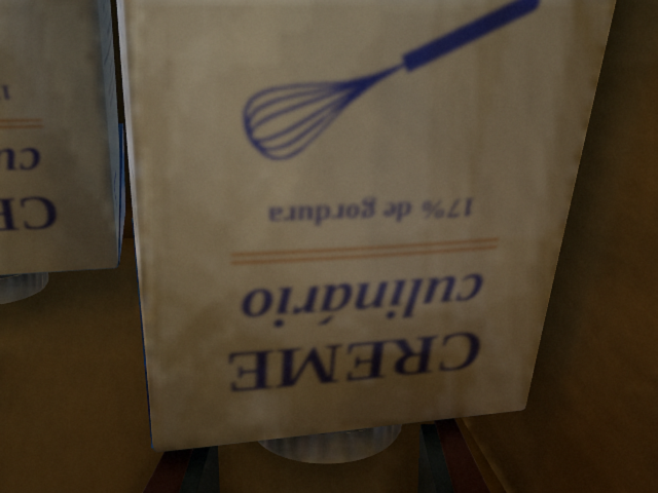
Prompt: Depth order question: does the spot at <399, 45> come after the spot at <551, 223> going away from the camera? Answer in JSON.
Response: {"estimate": false}

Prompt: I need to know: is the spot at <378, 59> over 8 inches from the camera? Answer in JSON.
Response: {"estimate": false}

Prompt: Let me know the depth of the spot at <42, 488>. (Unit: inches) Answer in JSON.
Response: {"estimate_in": 6.5}

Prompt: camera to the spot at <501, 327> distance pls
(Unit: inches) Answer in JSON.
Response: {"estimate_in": 5.5}

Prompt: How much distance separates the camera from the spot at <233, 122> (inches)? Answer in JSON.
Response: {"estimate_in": 4.3}

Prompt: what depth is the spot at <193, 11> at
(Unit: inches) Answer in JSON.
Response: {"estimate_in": 4.0}

